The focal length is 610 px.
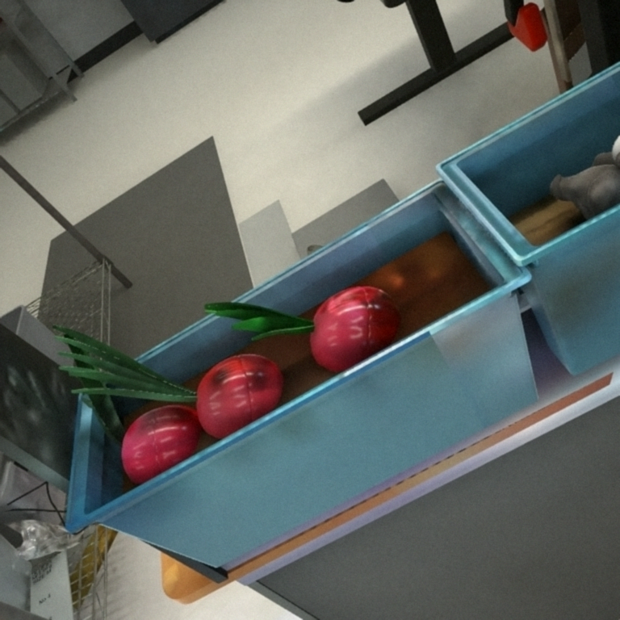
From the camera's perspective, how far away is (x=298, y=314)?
0.379 m

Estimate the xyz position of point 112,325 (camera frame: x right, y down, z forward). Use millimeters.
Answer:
(-612, 49, 1892)

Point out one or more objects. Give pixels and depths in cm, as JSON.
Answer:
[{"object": "red radish", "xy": [222, 407], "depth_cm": 32.8}, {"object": "toy radish", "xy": [365, 327], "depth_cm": 31.7}]

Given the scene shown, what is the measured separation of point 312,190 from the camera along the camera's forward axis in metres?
1.841

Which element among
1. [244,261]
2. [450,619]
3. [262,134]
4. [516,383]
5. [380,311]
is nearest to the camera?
[380,311]

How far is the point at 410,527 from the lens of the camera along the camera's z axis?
499mm

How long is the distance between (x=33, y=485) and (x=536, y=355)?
1133 millimetres

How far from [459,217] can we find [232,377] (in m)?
0.149

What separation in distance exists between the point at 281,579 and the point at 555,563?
0.291 metres

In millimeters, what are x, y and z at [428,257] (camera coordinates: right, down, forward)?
(68, -30, 351)

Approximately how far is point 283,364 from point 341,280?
0.206ft

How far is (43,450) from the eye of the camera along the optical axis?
0.342 meters

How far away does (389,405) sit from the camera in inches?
12.79

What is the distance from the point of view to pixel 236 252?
1818mm

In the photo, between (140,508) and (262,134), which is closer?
(140,508)

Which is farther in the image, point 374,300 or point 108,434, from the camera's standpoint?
point 108,434

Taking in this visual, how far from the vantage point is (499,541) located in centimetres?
55.1

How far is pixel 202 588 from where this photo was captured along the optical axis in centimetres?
46.0
